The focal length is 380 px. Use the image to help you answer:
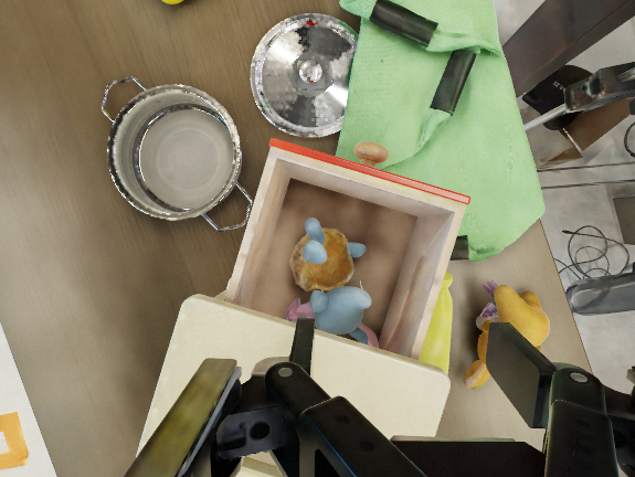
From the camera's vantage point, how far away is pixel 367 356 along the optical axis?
19.9 centimetres

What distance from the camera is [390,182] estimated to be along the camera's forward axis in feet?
0.68

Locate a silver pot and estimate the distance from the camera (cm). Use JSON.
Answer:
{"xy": [191, 133], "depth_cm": 30.8}

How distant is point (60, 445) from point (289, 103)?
0.34 metres

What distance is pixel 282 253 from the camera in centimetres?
29.4

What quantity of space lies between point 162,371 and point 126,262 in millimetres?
146

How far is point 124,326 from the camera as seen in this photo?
12.51 inches

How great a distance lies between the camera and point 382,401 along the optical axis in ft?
0.65

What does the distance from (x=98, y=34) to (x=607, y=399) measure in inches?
15.51

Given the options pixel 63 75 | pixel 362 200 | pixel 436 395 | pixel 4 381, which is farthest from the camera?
pixel 4 381

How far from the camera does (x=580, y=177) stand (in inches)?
38.22

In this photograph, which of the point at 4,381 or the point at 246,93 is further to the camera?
the point at 4,381

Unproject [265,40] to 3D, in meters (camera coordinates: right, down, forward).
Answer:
(-0.041, -0.159, 0.301)

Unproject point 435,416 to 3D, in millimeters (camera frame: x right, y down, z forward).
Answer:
(62, 94, 199)

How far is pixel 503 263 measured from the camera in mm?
303

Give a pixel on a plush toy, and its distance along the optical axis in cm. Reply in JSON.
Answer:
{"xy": [335, 264], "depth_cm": 25.9}

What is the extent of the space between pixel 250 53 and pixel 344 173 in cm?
16.6

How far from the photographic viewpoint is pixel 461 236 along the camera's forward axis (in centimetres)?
30.0
